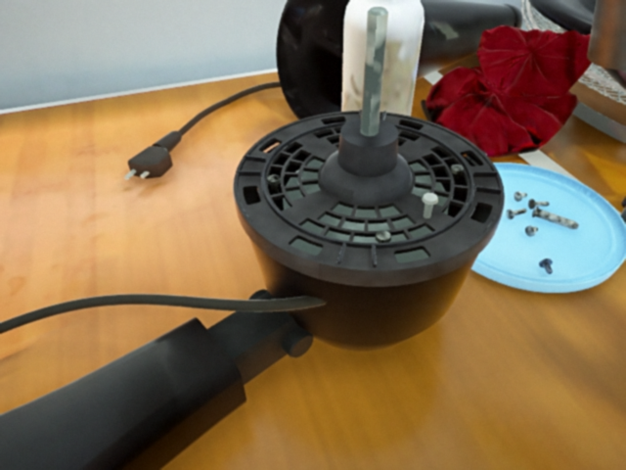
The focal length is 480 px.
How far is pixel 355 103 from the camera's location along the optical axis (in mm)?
318

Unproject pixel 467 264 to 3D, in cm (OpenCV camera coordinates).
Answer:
(6.7, 1.3, 20.8)

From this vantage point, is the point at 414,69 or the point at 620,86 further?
the point at 620,86

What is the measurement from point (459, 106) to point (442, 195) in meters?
0.212

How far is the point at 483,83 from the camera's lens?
403 mm

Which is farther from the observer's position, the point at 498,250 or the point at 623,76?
the point at 623,76

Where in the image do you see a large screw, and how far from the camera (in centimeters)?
(539, 211), 33.2 centimeters

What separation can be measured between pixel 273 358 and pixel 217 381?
40 millimetres

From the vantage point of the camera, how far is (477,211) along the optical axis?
9.55 inches

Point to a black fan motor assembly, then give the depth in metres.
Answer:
[360, 177], 0.215 metres

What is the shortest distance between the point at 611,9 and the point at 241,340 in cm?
18.6

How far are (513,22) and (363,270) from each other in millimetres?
489

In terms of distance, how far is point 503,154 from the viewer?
39.1 cm

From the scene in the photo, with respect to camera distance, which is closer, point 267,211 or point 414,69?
point 267,211

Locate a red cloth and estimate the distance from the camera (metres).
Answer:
[536,96], 0.386 metres

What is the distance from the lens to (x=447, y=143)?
25.1cm

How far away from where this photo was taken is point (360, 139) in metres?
0.210

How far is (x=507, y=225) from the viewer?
332 millimetres

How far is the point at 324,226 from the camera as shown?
20.5 cm

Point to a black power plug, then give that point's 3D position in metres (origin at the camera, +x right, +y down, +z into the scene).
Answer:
[152, 162], at (-0.126, -0.057, 0.373)

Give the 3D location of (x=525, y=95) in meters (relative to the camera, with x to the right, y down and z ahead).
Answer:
(0.173, -0.113, 0.388)
